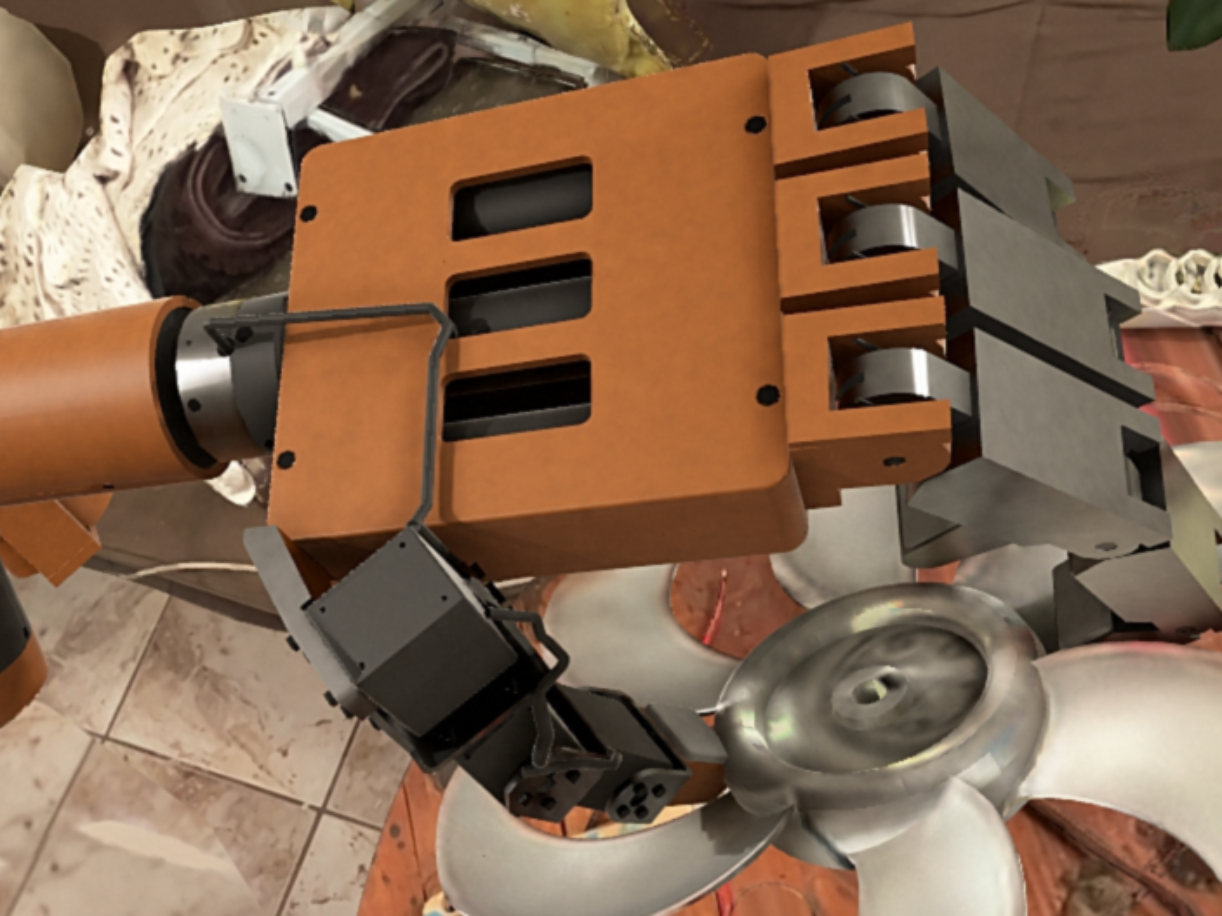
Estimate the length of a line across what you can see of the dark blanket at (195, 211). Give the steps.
Physical size ≈ 14.5 cm
Edge pixels: (165, 169), (248, 283)
Apparent size = √((248 − 165)² + (283 − 169)²) = 141 px
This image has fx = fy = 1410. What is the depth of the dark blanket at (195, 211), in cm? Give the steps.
Depth = focal length × physical size / apparent size = 1410 × 14.5 / 141 = 145.0 cm
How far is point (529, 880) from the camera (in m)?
0.436
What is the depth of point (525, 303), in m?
0.344
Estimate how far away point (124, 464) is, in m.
0.378
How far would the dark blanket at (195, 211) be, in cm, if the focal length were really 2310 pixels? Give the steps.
Depth = focal length × physical size / apparent size = 2310 × 14.5 / 141 = 237.6 cm
